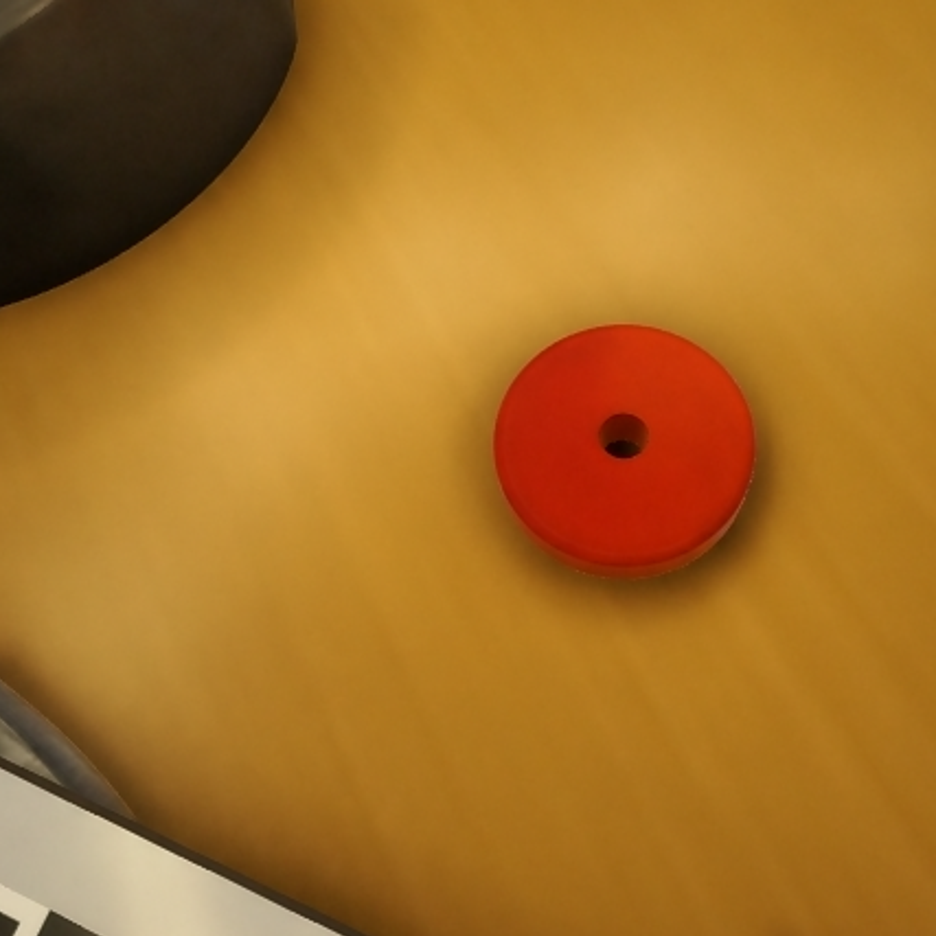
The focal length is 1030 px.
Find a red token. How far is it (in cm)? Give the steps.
Location: (625, 393)
Endpoints: (493, 451), (756, 451)
Size in pixels = 756 - 493 = 263 px
Actual size ~ 3.6 cm
Distance = focal length * actual size / size in pixels = 1030 * 3.6 / 263 = 14.1 cm
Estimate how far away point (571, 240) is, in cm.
16.9
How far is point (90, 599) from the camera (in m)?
0.15
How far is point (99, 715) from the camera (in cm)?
14.5
